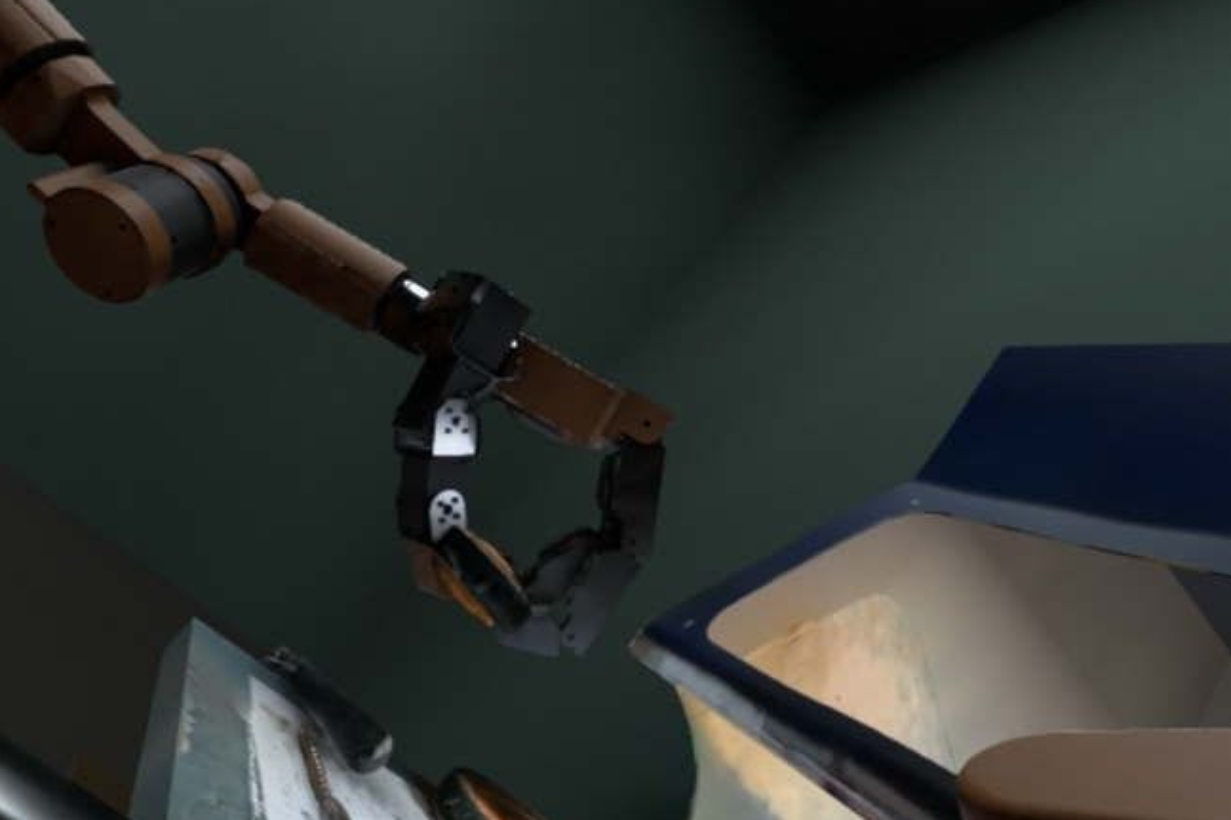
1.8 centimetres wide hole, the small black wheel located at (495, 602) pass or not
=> Nope.
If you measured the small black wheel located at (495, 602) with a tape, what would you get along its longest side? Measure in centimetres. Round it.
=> About 6 centimetres, I think.
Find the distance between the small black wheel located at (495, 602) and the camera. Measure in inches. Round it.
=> About 16 inches.
